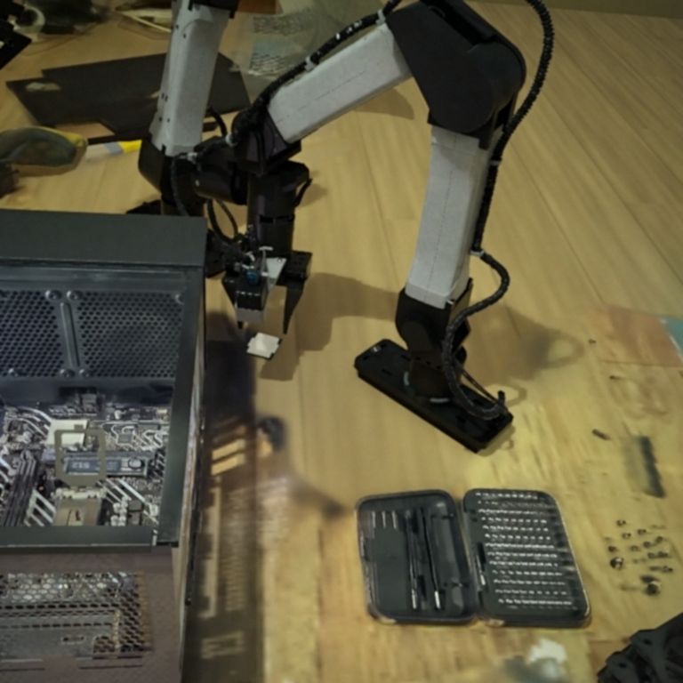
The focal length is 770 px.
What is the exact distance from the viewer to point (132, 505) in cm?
73.6

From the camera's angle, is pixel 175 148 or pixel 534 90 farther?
pixel 175 148

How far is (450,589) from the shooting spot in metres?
0.739

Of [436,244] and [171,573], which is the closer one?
[171,573]

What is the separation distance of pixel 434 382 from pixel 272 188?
0.288 m

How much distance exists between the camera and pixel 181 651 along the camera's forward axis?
64.5 cm

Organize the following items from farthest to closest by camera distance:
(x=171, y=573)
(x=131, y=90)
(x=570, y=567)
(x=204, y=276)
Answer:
(x=131, y=90) > (x=204, y=276) > (x=570, y=567) > (x=171, y=573)

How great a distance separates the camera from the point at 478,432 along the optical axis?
0.884 m

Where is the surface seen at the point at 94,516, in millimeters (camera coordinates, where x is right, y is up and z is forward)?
(-233, -165, 728)

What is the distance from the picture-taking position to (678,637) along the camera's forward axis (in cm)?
66.8

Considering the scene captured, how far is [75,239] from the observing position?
0.766 m

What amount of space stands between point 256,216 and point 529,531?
0.457 metres

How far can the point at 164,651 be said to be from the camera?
0.592 metres

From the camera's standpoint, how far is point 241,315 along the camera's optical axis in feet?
2.814

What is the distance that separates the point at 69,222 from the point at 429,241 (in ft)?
1.213

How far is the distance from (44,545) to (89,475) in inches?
9.99

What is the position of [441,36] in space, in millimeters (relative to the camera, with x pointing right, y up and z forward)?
(86, 262, 662)
